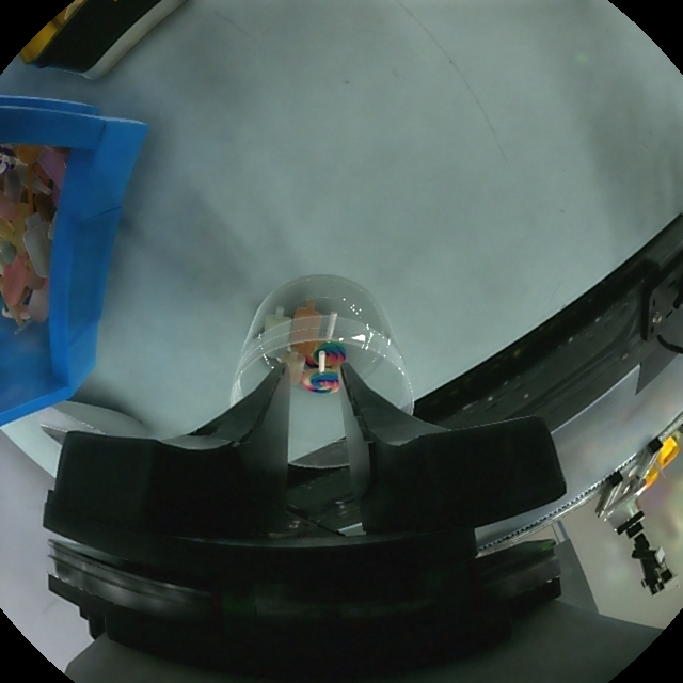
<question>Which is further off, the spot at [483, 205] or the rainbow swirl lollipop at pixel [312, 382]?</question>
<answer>rainbow swirl lollipop at pixel [312, 382]</answer>
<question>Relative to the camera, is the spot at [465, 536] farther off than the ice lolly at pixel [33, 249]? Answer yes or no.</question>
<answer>no</answer>
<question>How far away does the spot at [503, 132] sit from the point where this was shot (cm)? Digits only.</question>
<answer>11.6</answer>
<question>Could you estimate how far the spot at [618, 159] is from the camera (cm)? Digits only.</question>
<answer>11.4</answer>
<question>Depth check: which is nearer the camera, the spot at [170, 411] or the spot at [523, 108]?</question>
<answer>spot at [523, 108]</answer>
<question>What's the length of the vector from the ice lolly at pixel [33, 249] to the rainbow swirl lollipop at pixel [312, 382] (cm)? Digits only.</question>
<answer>17.5</answer>
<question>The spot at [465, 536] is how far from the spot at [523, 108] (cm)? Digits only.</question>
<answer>19.1</answer>
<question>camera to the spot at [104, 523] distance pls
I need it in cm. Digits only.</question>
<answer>2.4</answer>
